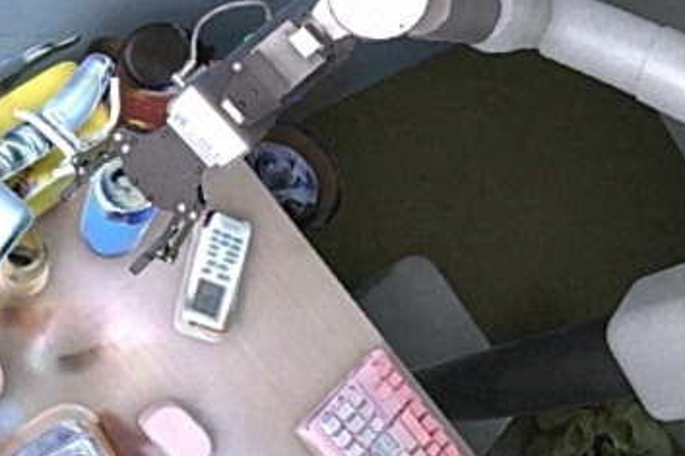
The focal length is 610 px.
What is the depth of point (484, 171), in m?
2.000
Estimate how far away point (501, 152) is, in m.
2.077
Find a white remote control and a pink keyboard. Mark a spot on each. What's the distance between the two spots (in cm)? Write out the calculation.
White remote control: pixel (218, 235), depth ≈ 61.8 cm
Pink keyboard: pixel (402, 437), depth ≈ 67.5 cm
Gap across the image ≈ 29.5 cm
Depth gap = 67.5 - 61.8 = 5.7 cm
Total distance = √(gap across the image² + depth gap²) = √(29.5² + 5.7²) = 30.0 cm
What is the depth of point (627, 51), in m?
0.549
